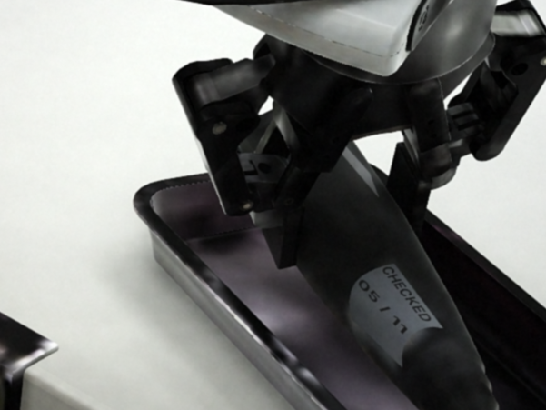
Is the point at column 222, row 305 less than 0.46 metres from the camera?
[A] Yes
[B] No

B

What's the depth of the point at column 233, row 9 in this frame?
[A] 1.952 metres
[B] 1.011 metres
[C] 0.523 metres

C

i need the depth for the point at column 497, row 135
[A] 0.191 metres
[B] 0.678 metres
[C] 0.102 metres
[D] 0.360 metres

B

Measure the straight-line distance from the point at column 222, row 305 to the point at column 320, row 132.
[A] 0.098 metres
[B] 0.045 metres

A

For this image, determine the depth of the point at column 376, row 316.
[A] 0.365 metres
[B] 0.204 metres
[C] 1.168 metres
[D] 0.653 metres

D

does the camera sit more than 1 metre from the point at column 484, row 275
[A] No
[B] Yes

A

